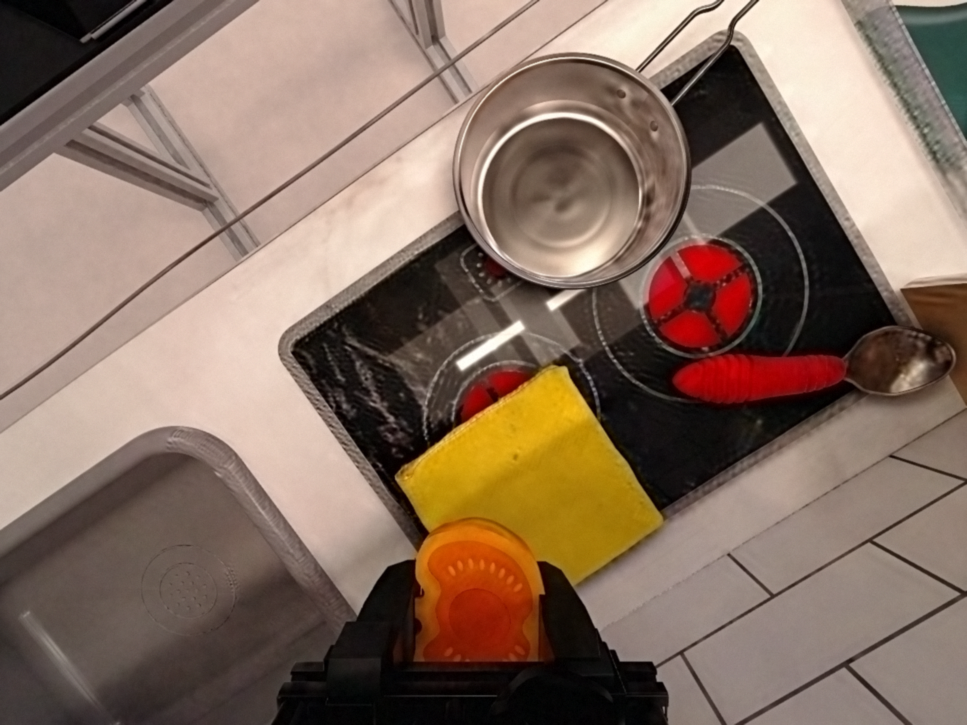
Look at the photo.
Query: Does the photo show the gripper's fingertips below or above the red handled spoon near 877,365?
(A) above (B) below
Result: (B) below
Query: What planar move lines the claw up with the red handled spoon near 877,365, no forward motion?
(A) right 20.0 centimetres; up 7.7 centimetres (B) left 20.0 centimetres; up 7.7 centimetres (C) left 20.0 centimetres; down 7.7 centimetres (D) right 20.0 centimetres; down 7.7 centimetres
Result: (A) right 20.0 centimetres; up 7.7 centimetres
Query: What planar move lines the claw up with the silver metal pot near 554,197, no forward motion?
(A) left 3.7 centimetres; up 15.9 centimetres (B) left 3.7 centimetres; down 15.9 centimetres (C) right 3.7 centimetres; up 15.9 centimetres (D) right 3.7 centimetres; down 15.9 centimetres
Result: (C) right 3.7 centimetres; up 15.9 centimetres
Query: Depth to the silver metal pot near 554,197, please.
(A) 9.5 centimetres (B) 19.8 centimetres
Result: (B) 19.8 centimetres
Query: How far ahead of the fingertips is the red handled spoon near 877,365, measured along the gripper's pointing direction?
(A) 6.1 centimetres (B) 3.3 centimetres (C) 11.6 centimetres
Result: (A) 6.1 centimetres
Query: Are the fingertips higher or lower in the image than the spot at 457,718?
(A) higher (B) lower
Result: (A) higher
